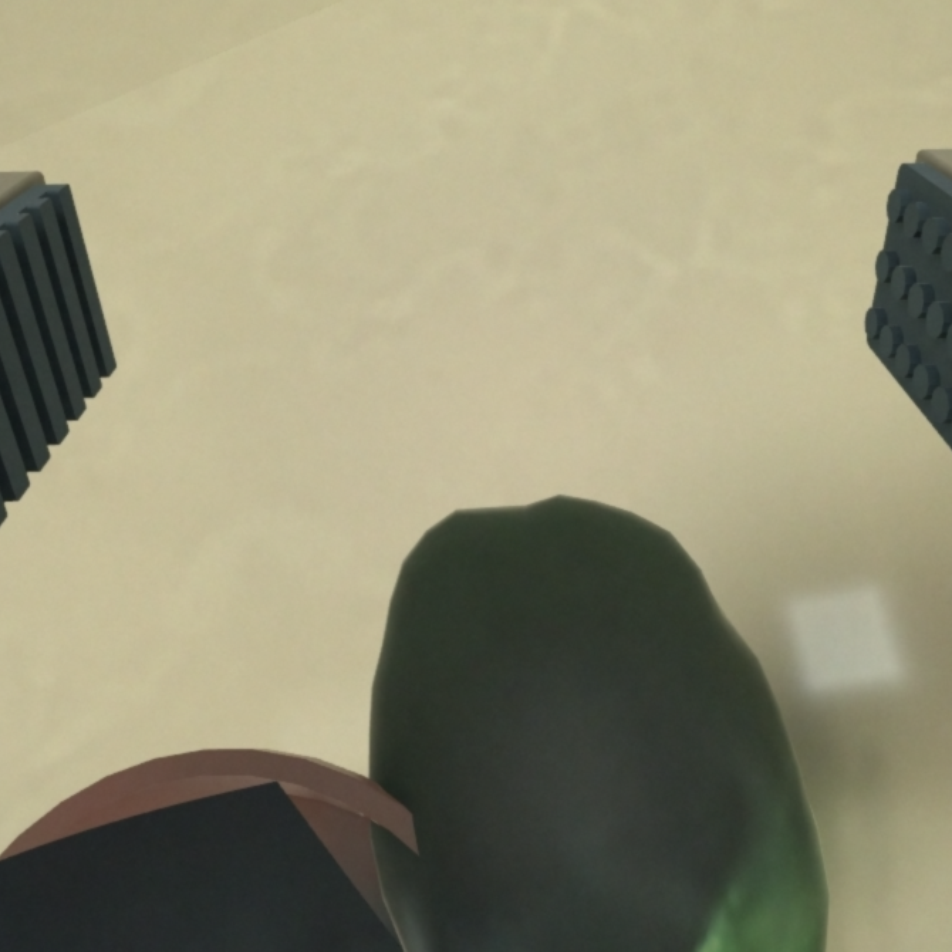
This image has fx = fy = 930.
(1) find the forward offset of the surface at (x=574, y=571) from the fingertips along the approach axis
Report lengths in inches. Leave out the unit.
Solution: 10.2
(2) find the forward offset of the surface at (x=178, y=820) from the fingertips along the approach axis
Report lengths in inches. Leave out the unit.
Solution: 6.7
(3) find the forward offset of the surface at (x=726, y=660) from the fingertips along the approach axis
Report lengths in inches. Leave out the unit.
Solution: 8.8
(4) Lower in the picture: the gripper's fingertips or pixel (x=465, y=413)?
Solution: pixel (x=465, y=413)
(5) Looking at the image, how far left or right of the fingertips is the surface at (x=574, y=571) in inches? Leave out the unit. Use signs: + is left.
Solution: -1.6
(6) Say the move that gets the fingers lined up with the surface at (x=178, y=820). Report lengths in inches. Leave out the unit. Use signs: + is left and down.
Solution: (5.6, 13.1)
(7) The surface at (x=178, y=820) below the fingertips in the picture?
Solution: yes
